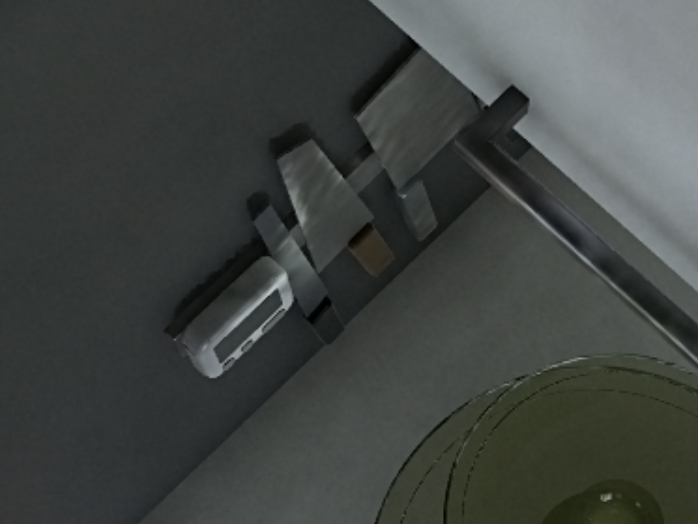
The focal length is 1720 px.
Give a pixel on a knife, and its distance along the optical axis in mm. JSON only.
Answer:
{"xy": [279, 244], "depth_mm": 1019}

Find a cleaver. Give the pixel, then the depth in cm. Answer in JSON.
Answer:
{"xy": [399, 137], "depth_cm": 104.8}

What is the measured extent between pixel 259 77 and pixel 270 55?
0.015 metres

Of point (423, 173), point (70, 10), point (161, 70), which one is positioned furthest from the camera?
point (423, 173)

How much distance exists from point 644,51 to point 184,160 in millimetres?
300

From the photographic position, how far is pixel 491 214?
4.324ft

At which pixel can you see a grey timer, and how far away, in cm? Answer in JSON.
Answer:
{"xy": [244, 300], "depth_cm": 99.9}

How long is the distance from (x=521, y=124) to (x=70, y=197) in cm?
21.0

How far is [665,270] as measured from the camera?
4.248 feet

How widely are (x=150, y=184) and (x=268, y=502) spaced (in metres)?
0.455

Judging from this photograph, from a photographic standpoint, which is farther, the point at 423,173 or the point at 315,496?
the point at 315,496

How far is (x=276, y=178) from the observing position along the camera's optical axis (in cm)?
97.3

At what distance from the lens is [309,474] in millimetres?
1257

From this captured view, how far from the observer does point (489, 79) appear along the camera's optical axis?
0.775m

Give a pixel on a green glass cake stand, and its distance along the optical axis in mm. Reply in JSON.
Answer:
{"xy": [558, 468], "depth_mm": 1018}

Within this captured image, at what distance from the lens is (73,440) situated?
1027 millimetres

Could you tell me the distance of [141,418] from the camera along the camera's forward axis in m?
1.091

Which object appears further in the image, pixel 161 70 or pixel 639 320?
pixel 639 320

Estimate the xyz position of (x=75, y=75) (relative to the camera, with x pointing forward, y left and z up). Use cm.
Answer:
(71.9, 11.4, 7.8)

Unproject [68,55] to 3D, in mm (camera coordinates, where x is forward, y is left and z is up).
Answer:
(703, 114, 84)

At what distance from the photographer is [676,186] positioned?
698 millimetres
